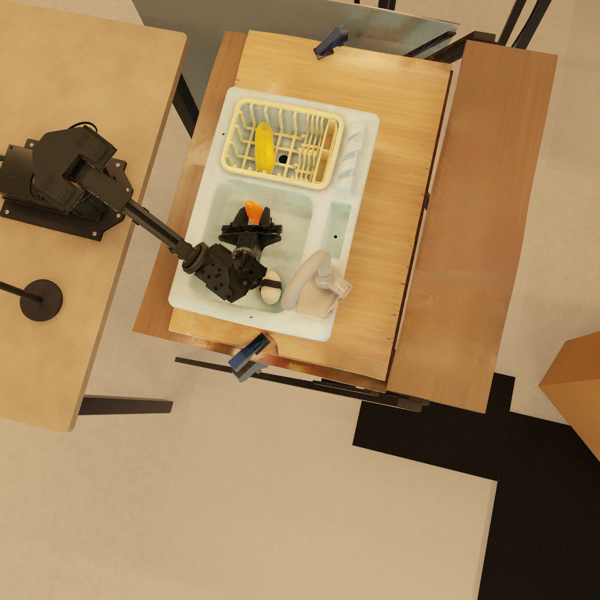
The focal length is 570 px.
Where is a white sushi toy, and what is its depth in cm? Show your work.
Position in the image: (274, 285)
Edges: (265, 302), (275, 272)
Span in pixels = √((275 − 265)² + (302 − 272)²) = 32 px
Real span ≈ 5.2 cm
Distance from the camera = focal length × real span ÷ span in pixels = 570 × 5.2 ÷ 32 = 92.6 cm
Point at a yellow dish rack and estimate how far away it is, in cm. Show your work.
Position in the image: (327, 169)
Edges: (227, 132), (337, 154)
Span in pixels = √((337 − 227)² + (154 − 132)²) = 112 px
Real span ≈ 18.5 cm
Distance from the camera = focal length × real span ÷ span in pixels = 570 × 18.5 ÷ 112 = 94.2 cm
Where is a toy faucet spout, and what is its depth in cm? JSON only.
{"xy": [322, 257], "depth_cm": 71.9}
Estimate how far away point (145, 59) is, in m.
1.099
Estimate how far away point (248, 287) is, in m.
0.824
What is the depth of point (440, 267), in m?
0.884
